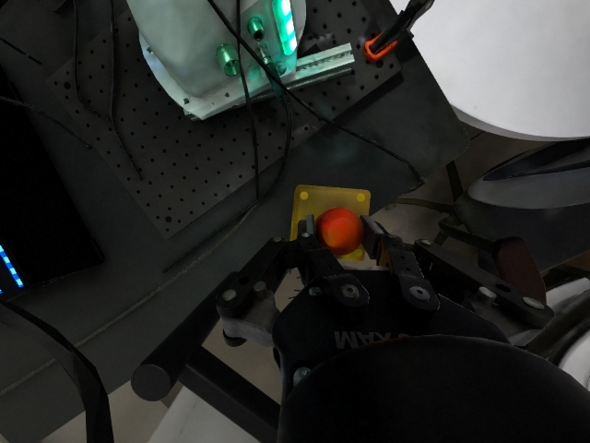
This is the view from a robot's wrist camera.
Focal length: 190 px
[INFO] nearer to lens (the spot at 408,327 / the cord located at 75,77): The spot at 408,327.
[INFO] sensor-to-spot at 361,197 distance: 18.0 cm.
[INFO] the spot at 352,203 depth from viewpoint: 18.1 cm.
